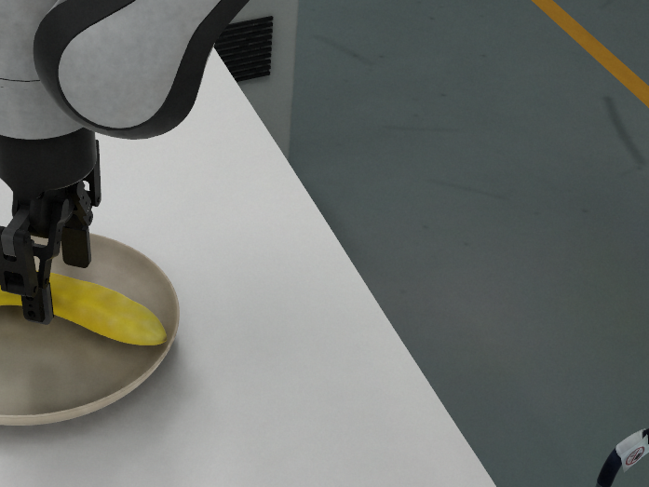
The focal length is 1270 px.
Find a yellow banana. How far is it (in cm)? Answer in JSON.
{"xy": [101, 307], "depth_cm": 97.5}
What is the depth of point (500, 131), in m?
2.825
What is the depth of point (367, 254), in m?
2.436
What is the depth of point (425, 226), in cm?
252.0
